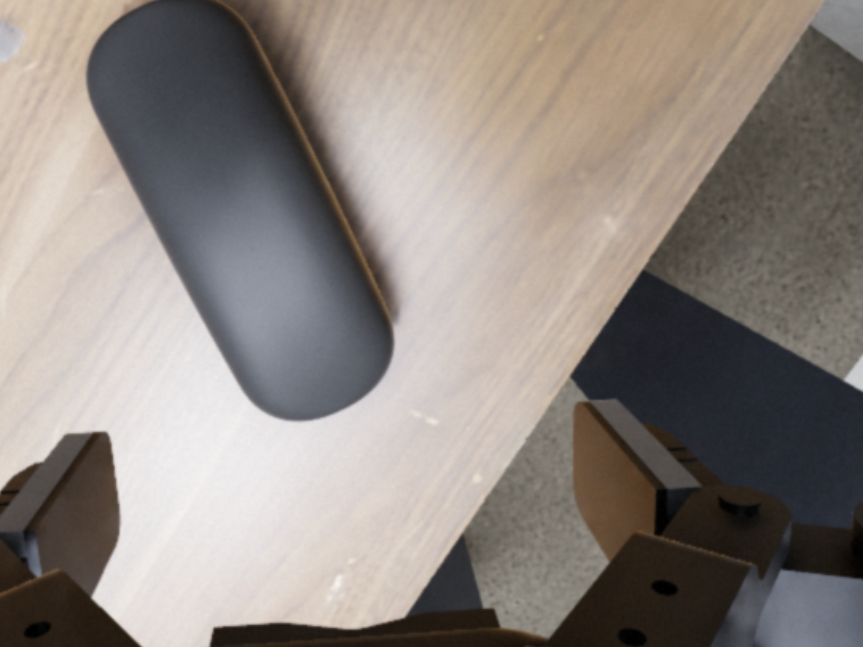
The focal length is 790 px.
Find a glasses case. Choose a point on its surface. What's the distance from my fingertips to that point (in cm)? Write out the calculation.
Where the fingertips would meet: at (345, 452), depth ≈ 15.3 cm
Glasses case: at (203, 152), depth ≈ 26.7 cm
Forward = object depth − fingertip depth = 26.7 − 15.3 = 11.4 cm
Right of the fingertips ≈ -4.9 cm
Down from the fingertips ≈ -7.6 cm
Total distance = √(forward² + right² + down²) = √(11.4² + (-4.9)² + (-7.6)²) = 14.6 cm
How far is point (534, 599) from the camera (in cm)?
133.5
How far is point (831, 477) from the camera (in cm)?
47.2
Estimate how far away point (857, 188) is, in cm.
118.9
